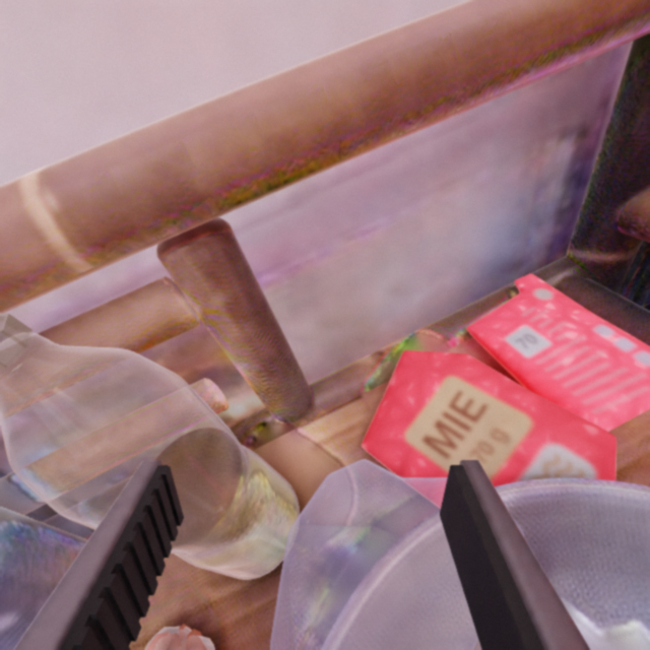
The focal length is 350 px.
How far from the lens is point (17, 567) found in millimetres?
218

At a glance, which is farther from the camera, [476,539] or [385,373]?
[385,373]

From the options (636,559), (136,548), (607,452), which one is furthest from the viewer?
(607,452)

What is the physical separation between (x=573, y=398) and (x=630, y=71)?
261 mm

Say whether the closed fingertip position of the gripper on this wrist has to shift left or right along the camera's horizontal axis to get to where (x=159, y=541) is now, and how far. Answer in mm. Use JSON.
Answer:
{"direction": "left", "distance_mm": 37}

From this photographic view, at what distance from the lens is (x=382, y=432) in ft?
0.953

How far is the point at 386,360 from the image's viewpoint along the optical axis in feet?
1.223

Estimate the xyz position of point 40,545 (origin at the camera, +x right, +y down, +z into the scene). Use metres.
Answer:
(-0.196, 0.152, 0.240)

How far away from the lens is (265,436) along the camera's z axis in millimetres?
355

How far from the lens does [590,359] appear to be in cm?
27.6

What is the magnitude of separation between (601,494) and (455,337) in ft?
0.658

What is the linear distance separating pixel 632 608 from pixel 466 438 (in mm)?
115

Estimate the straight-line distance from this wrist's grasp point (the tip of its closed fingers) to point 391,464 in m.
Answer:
0.200

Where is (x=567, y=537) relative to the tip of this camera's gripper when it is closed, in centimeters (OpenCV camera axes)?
(14.1, 8.1, 9.4)

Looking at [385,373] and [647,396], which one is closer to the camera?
[647,396]

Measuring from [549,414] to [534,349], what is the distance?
7.4cm

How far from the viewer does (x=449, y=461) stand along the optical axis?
256mm

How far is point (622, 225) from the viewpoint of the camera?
0.332 m

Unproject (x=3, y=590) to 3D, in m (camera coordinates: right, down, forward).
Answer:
(-0.191, 0.158, 0.207)

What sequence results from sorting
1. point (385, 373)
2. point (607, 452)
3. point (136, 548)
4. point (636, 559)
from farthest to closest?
point (385, 373) → point (607, 452) → point (636, 559) → point (136, 548)

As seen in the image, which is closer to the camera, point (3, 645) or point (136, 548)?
point (136, 548)

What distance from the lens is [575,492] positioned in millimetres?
195

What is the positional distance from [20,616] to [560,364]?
410 millimetres

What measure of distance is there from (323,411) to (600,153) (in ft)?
1.180

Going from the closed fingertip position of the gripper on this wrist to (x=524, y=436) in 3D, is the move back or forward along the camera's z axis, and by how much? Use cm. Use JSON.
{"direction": "forward", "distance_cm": 13.4}

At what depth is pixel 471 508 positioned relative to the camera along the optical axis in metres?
0.078

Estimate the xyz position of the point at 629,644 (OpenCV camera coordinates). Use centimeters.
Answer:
(16.1, 16.9, 18.4)
